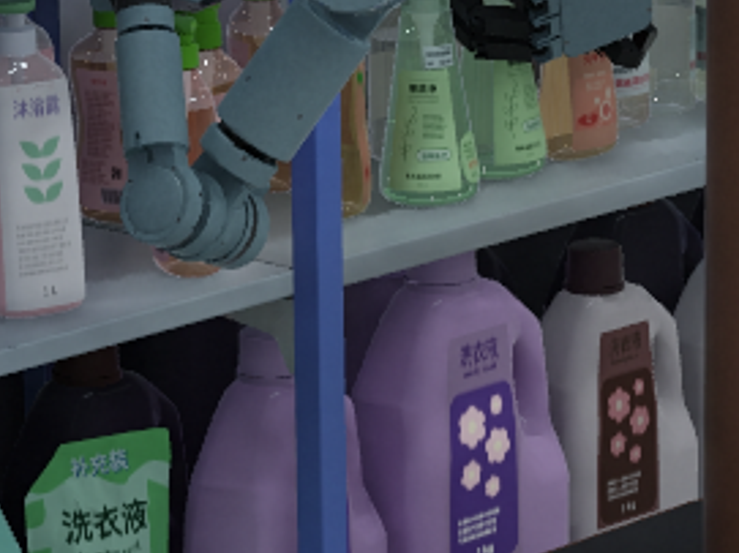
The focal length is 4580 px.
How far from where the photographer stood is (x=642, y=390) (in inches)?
162.17

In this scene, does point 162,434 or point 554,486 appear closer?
point 162,434

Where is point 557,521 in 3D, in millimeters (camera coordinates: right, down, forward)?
(167, 218, 4056)

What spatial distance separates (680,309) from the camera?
13.949 feet

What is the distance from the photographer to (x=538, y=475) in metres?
4.031

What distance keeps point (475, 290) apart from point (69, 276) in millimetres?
493

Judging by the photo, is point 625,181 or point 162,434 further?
point 625,181

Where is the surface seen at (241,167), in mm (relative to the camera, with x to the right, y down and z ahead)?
(-93, -79, 3319)

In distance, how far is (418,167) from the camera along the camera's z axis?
390.4 centimetres

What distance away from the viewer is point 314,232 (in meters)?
3.682

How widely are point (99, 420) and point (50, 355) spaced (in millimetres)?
280

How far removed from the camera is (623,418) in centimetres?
410.4

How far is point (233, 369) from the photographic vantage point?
402.8cm

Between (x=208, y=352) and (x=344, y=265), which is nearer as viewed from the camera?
(x=344, y=265)

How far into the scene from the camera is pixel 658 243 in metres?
4.292

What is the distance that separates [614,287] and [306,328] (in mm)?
471

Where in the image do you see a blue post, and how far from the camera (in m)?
(325,314), 3.703 m

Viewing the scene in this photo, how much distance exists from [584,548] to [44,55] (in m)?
0.618
